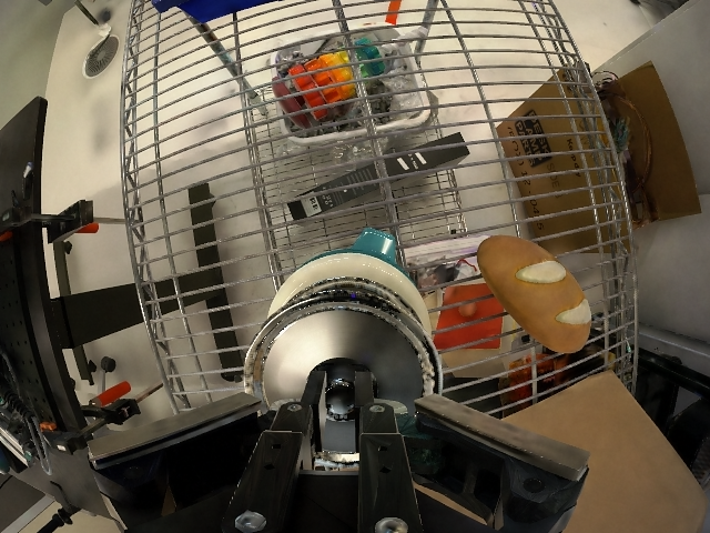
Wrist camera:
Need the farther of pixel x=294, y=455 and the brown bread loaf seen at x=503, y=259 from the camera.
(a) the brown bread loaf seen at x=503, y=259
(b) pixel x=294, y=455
(a) the brown bread loaf seen at x=503, y=259
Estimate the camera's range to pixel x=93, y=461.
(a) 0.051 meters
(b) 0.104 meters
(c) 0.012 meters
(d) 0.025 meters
(a) 0.051 meters
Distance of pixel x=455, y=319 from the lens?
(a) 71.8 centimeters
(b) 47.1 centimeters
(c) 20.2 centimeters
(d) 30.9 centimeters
(b) 47.1 centimeters
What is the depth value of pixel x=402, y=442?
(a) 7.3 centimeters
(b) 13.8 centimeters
(a) 7.3 centimeters
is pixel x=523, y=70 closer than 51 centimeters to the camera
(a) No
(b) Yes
(a) No
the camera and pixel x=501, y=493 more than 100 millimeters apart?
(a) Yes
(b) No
(b) No
